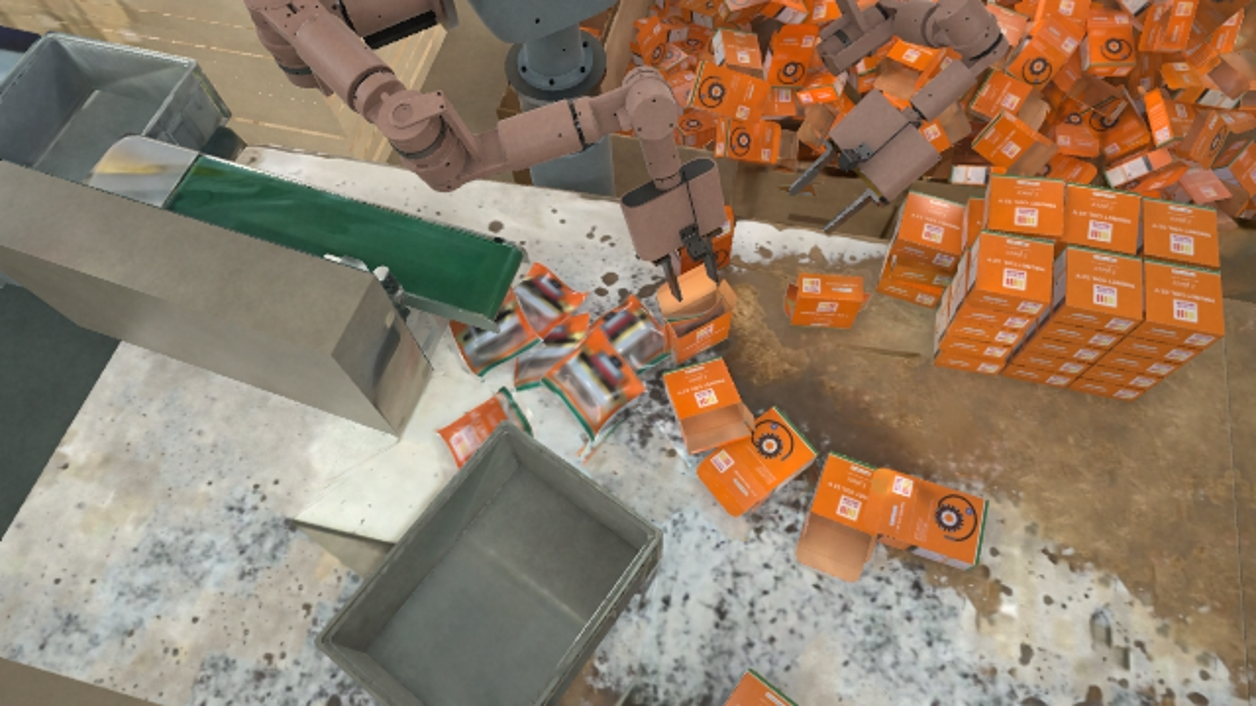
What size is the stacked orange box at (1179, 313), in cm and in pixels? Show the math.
Physical size: about 11.4 cm
Edge pixels: (1174, 343), (1189, 266)
Size in pixels = sqrt((1189 - 1174)^2 + (343 - 266)^2) = 78 px
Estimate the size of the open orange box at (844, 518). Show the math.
Physical size: about 17.8 cm
Edge pixels: (826, 572), (863, 463)
Size in pixels = sqrt((863 - 826)^2 + (572 - 463)^2) = 115 px
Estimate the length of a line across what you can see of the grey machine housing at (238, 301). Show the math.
Physical size: about 36.2 cm
Edge pixels: (218, 374), (275, 174)
Size in pixels = sqrt((275 - 218)^2 + (374 - 174)^2) = 208 px
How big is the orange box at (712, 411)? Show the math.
Physical size: about 14.9 cm
Edge pixels: (695, 362), (723, 444)
Size in pixels = sqrt((723 - 695)^2 + (444 - 362)^2) = 87 px
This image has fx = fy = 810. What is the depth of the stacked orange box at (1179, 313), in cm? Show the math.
Depth = focal length * physical size / size in pixels = 810 * 11.4 / 78 = 118.4 cm
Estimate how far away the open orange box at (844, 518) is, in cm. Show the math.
Depth = focal length * physical size / size in pixels = 810 * 17.8 / 115 = 125.4 cm
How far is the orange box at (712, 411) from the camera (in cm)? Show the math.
Depth = focal length * physical size / size in pixels = 810 * 14.9 / 87 = 138.7 cm
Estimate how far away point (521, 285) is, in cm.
144.4
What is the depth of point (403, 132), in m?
0.92
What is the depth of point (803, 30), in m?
1.98
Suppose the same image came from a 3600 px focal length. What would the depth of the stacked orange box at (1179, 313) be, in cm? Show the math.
Depth = focal length * physical size / size in pixels = 3600 * 11.4 / 78 = 526.2 cm
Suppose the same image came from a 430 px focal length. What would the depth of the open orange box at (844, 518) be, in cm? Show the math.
Depth = focal length * physical size / size in pixels = 430 * 17.8 / 115 = 66.6 cm
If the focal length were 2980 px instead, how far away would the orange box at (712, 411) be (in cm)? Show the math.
Depth = focal length * physical size / size in pixels = 2980 * 14.9 / 87 = 510.4 cm
